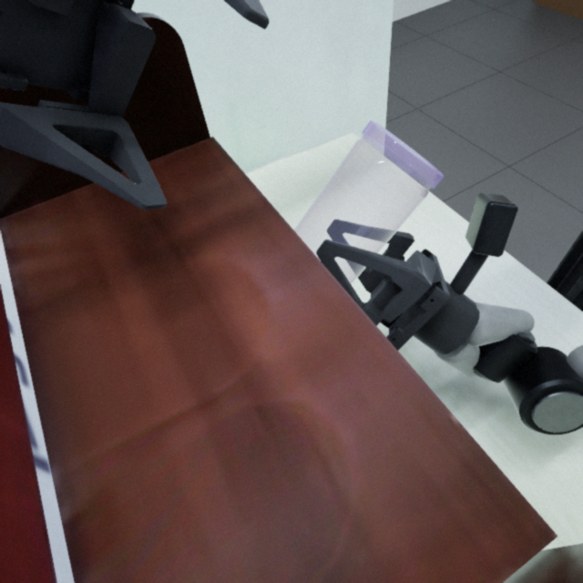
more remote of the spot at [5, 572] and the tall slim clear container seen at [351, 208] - The tall slim clear container seen at [351, 208]
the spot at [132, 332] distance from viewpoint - 26 cm
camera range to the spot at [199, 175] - 35 cm
